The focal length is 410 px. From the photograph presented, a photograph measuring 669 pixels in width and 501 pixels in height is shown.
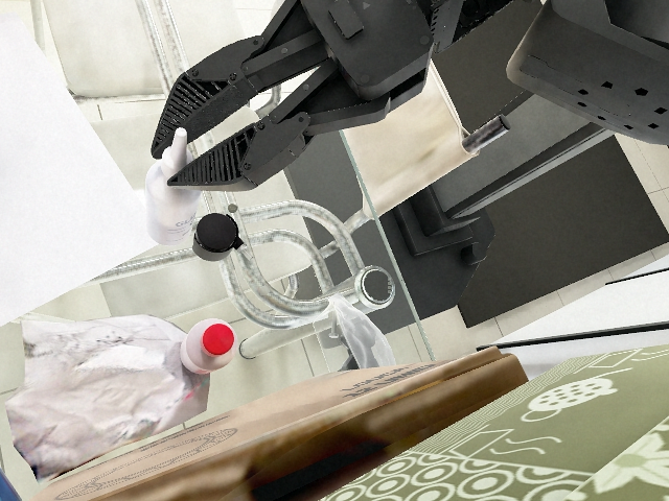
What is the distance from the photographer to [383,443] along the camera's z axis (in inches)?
6.57

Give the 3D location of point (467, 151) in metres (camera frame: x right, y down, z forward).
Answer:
(0.166, -0.124, 0.528)

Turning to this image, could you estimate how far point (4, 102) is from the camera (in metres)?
0.386

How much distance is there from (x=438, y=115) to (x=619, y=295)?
4.410 feet

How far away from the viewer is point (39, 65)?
412 millimetres

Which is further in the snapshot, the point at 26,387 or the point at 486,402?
the point at 26,387

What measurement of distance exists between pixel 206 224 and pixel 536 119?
700 millimetres

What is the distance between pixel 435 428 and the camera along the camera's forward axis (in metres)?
0.180

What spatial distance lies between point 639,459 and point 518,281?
1.743 meters

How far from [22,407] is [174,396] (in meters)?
0.110

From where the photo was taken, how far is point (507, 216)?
1.766 m

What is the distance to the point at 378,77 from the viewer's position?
216 millimetres

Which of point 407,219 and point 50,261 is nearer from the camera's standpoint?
point 50,261

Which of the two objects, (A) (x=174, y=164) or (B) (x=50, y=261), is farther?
(B) (x=50, y=261)

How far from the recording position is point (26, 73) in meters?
0.404

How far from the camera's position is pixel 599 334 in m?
1.082

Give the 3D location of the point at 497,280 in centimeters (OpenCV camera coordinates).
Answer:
(62.3, 11.4, 162.6)
